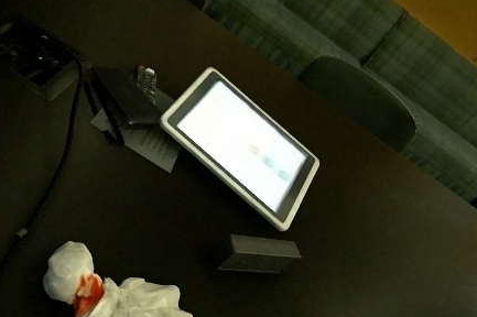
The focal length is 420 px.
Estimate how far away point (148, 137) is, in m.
0.677
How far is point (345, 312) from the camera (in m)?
0.661
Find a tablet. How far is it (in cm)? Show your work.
Position in the image: (225, 120)
Endpoints: (182, 93), (302, 199)
Size in pixels = √((302 - 182)² + (199 - 93)²) = 160 px
Physical size ≈ 27.3 cm
Distance from the camera = focal length · physical size / size in pixels = 420 · 27.3 / 160 = 71.7 cm
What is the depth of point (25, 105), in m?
0.583
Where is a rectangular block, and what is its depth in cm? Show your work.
Position in the image: (268, 258)
Endpoints: (210, 251), (300, 256)
Size in pixels = √((300 - 210)² + (256 - 251)²) = 90 px
Physical size ≈ 13.4 cm
Distance from the camera = focal length · physical size / size in pixels = 420 · 13.4 / 90 = 62.5 cm
